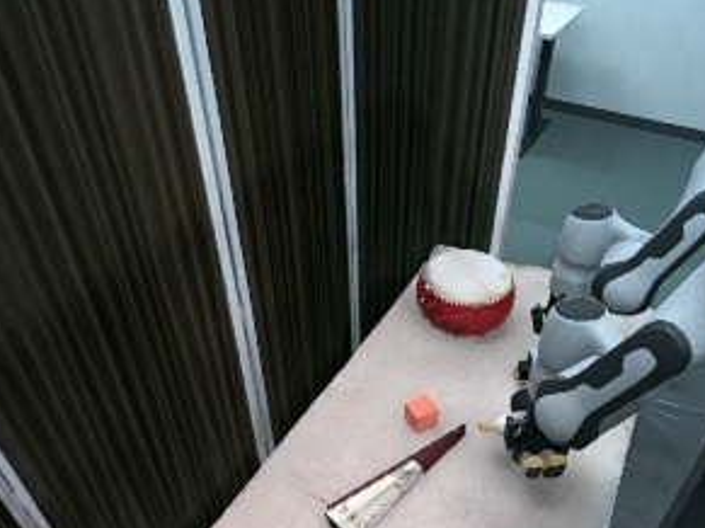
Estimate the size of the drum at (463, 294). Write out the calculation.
Actual size ≈ 22.9 cm
Opposite edges: (416, 294), (516, 294)
Size in pixels = 516 - 416 = 100 px
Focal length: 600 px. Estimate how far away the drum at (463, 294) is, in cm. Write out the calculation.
Depth = focal length * actual size / size in pixels = 600 * 22.9 / 100 = 137.4 cm
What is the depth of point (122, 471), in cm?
116.9
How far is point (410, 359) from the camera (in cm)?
135.8
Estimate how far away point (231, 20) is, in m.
1.034
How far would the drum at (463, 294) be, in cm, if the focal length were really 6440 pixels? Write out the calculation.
Depth = focal length * actual size / size in pixels = 6440 * 22.9 / 100 = 1474.8 cm
